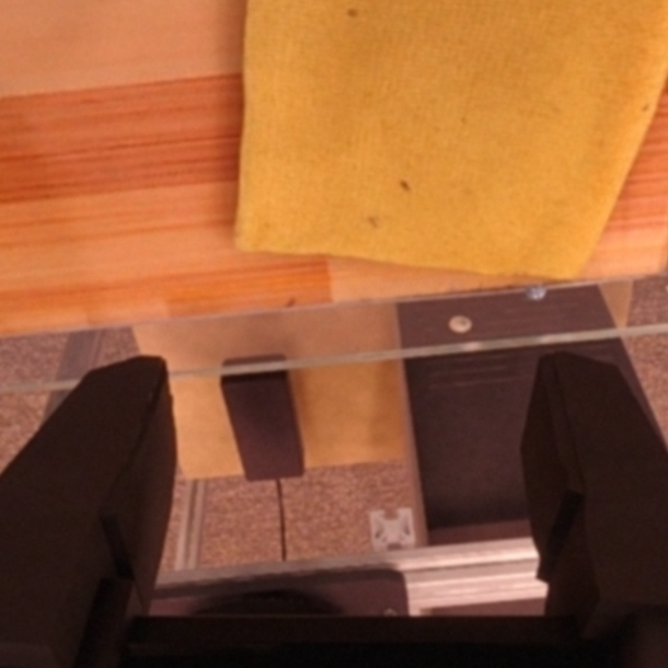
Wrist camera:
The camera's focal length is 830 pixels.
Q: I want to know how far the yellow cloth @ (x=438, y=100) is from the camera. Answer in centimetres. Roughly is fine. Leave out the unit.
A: 20
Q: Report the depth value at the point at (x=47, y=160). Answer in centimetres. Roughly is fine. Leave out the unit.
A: 22
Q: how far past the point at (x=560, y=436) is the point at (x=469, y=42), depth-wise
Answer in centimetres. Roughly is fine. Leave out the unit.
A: 8
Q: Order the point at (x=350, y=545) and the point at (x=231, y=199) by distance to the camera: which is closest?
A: point at (x=231, y=199)
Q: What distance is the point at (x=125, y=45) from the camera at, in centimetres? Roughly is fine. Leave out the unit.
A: 20
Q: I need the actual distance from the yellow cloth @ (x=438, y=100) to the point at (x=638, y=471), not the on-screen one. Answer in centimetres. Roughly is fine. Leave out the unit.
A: 12
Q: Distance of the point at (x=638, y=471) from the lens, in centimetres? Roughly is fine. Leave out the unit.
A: 10
